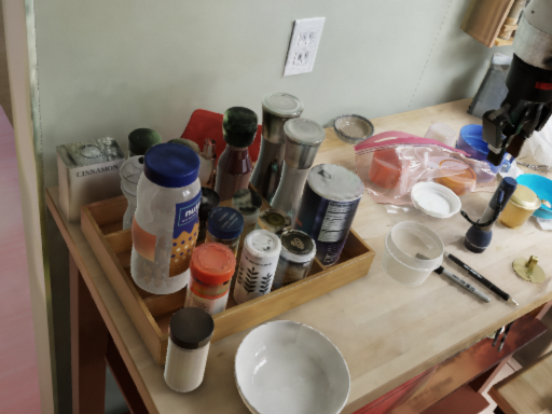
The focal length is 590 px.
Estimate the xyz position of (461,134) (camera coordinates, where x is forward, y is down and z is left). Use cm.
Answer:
(121.7, -15.3, -39.1)

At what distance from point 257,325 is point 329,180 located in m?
0.23

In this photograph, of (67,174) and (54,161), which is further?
(54,161)

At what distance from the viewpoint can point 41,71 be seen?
815 mm

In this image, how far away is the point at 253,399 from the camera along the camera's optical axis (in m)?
0.73

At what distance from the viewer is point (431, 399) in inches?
50.00

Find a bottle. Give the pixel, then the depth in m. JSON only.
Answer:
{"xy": [160, 252], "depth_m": 0.720}

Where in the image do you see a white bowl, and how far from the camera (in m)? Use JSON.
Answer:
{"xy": [272, 357], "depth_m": 0.779}

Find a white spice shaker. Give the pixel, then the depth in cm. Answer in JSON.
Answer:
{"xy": [250, 281], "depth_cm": 79.7}

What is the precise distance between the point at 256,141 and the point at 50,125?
0.33m

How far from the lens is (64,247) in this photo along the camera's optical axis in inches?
41.67

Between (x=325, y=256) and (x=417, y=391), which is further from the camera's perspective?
(x=417, y=391)

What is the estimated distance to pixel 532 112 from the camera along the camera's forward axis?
2.671ft

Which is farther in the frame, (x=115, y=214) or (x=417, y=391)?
(x=417, y=391)

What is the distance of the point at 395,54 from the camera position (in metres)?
1.23

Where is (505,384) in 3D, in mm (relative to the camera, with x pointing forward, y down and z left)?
(899, 270, -349)

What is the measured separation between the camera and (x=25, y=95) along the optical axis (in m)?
0.85

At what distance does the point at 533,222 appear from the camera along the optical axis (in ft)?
3.72

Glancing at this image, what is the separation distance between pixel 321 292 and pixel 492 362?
0.70 meters

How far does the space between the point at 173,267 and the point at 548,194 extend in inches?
32.49
